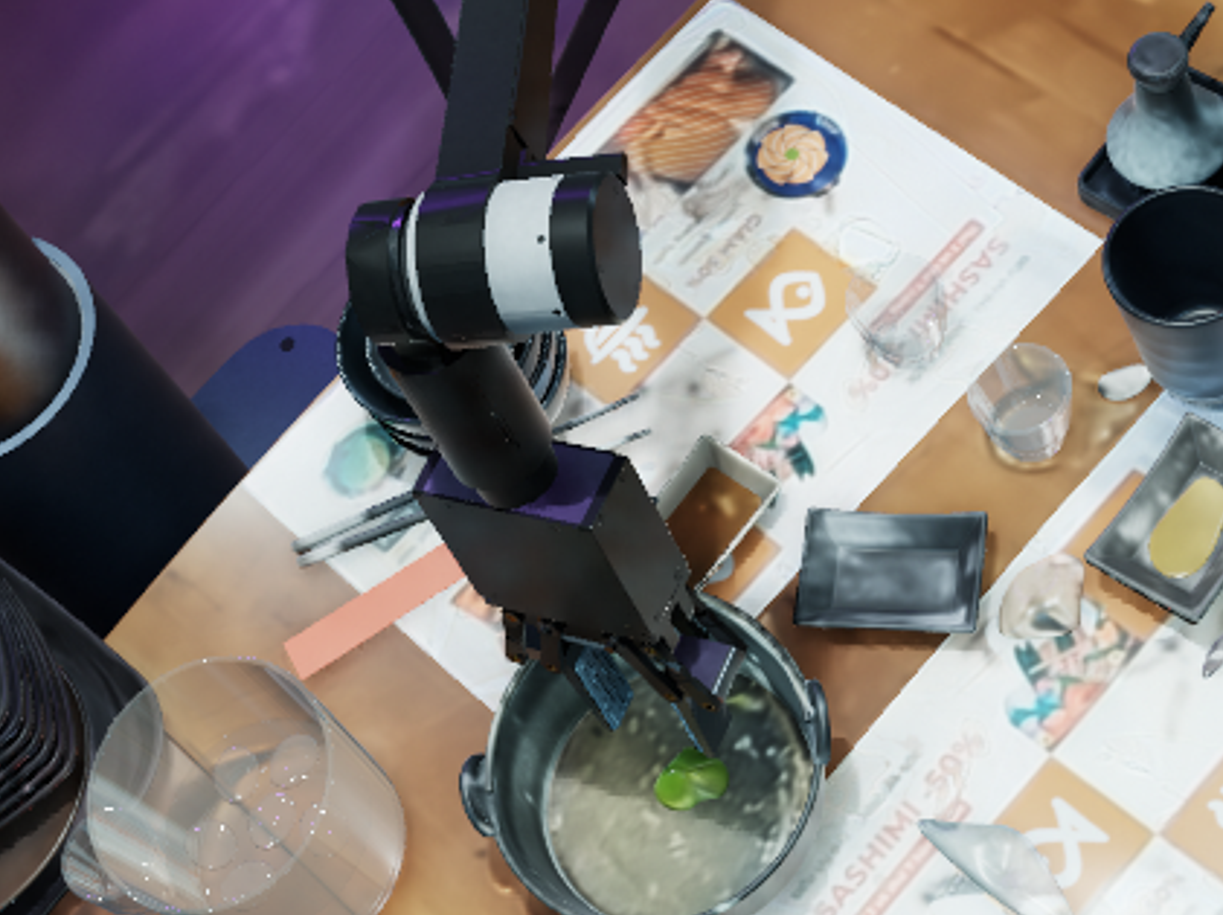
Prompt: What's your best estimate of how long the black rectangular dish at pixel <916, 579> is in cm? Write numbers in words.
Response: Nine centimetres.

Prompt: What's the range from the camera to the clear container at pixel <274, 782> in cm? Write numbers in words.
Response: One hundred forty-six centimetres.

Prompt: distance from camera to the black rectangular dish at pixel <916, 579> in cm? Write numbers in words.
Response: One hundred forty-five centimetres.

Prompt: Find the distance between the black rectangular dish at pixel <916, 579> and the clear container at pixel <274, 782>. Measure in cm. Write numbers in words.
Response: Thirty-five centimetres.

